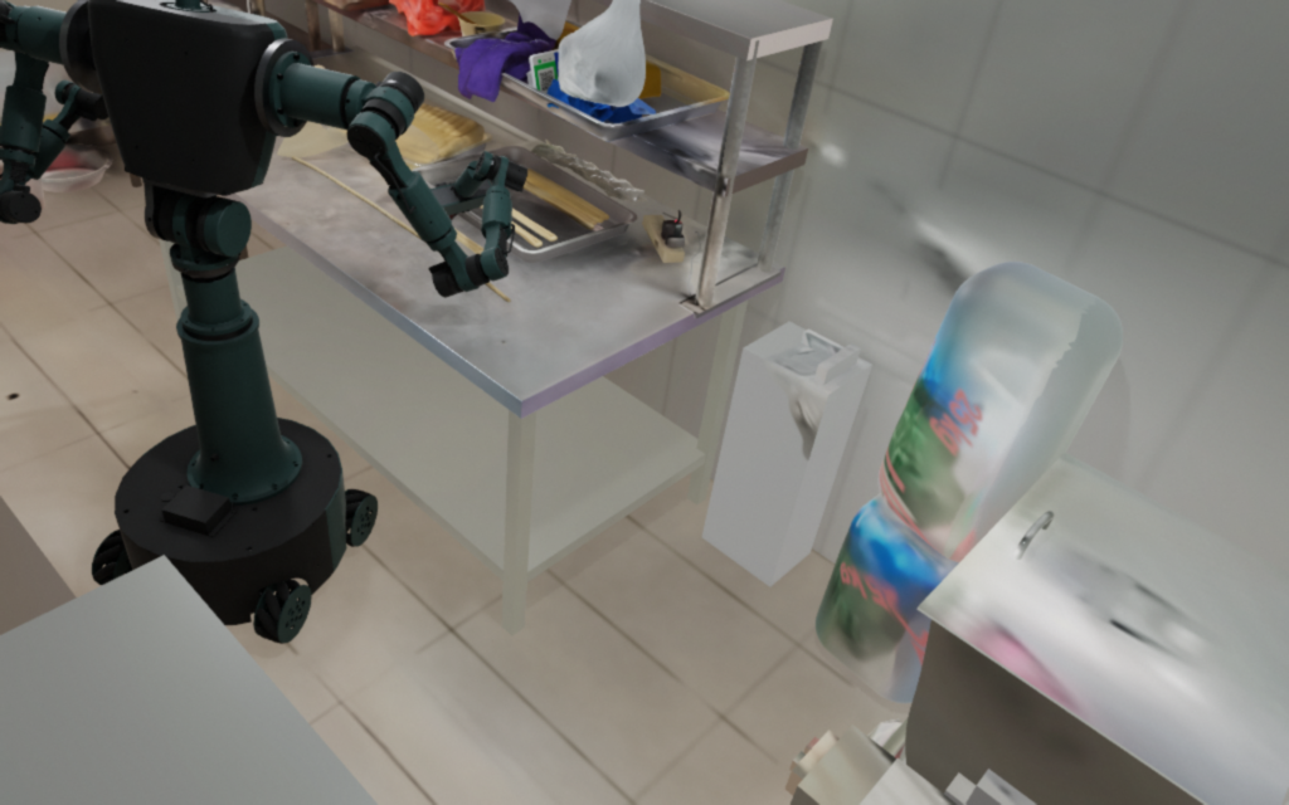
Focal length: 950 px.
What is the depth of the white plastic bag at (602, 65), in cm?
180.5
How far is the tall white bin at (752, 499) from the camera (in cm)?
243.5
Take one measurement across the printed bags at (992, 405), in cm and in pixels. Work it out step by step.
Real span: about 58.8 cm
Edge pixels: (921, 536), (1062, 279)
Apparent span = sqrt((1062 - 921)^2 + (536 - 279)^2) = 293 px
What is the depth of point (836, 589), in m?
2.19
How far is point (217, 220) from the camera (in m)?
1.77
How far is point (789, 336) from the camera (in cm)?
227.3
